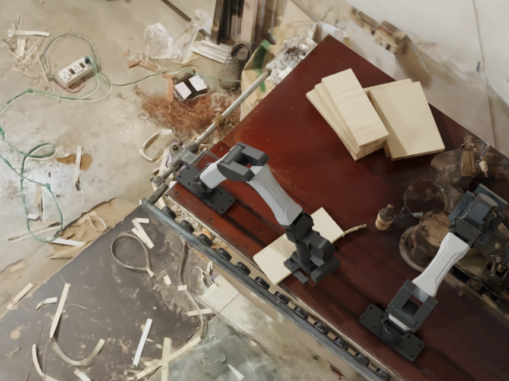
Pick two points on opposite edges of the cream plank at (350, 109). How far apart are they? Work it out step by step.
True size ≈ 11.4 cm
Edges: (340, 115), (369, 99)
Size in pixels = √((369 − 340)² + (115 − 99)²) = 33 px
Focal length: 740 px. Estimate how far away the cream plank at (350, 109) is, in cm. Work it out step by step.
Distance from the camera = focal length × true size / size in pixels = 740 × 11.4 / 33 = 255.6 cm
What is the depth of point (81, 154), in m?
3.470
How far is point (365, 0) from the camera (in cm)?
301.7
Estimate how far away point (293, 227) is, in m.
2.040
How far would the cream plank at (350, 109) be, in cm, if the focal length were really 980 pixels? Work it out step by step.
Distance from the camera = focal length × true size / size in pixels = 980 × 11.4 / 33 = 338.5 cm
